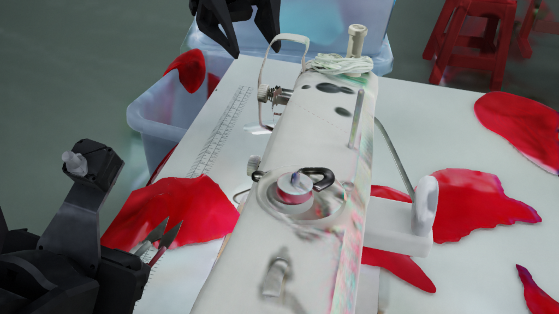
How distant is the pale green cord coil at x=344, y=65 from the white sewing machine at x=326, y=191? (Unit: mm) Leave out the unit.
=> 156
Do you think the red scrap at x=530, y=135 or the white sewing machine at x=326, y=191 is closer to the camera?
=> white sewing machine
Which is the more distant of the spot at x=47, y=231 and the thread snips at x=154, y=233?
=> thread snips at x=154, y=233
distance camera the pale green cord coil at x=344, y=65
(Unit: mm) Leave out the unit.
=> 423
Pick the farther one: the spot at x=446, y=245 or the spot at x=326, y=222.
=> spot at x=446, y=245
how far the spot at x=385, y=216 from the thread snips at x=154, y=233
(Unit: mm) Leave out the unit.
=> 214
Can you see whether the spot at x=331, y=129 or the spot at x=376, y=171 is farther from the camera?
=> spot at x=376, y=171
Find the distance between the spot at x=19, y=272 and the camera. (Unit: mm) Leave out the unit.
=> 278
